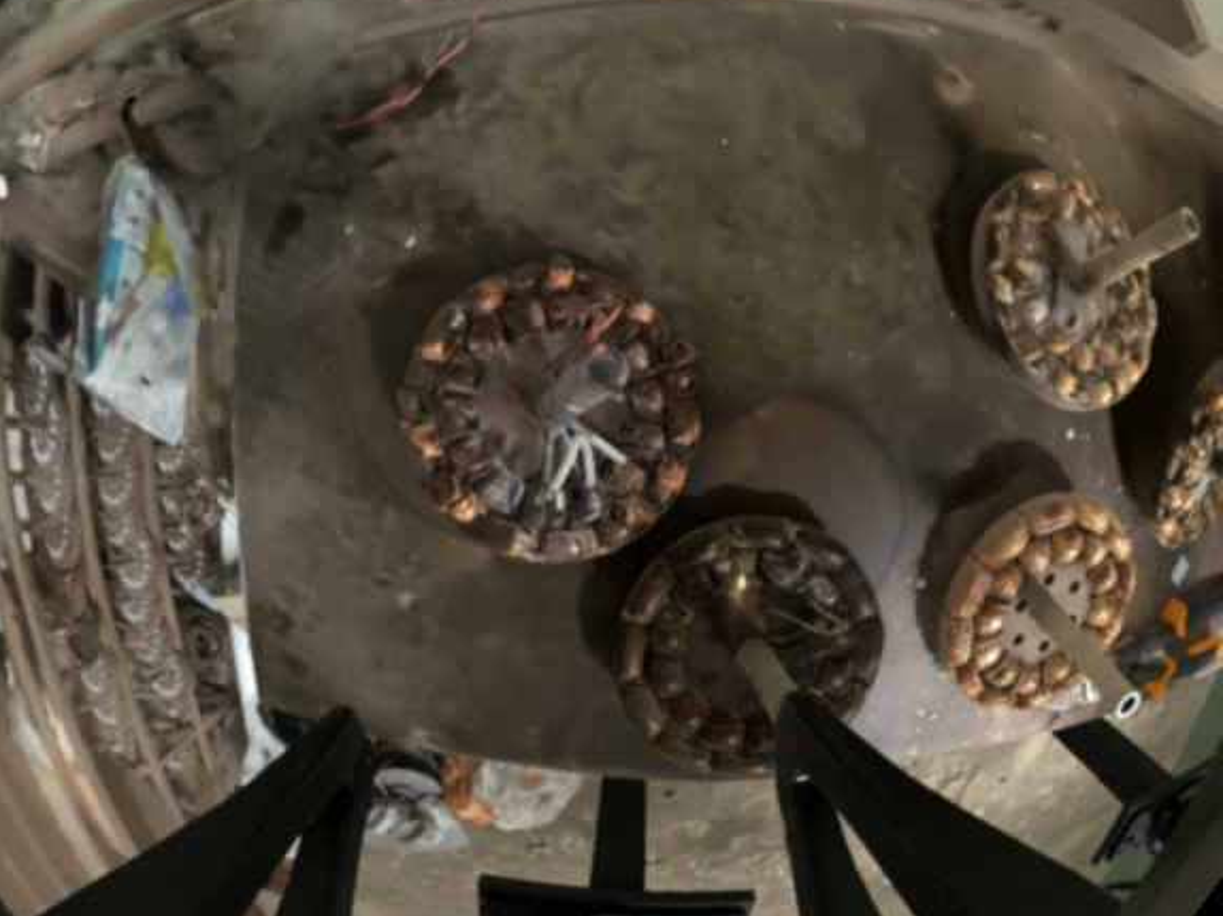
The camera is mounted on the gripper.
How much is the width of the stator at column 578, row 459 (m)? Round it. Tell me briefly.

Approximately 0.14 m.

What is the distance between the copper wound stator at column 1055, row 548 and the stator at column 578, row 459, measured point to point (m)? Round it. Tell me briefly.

Approximately 0.28 m.

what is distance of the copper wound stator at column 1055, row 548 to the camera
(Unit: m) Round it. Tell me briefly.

It's roughly 0.22 m from the lens.

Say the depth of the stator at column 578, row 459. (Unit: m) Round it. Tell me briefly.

It's roughly 0.26 m from the lens.

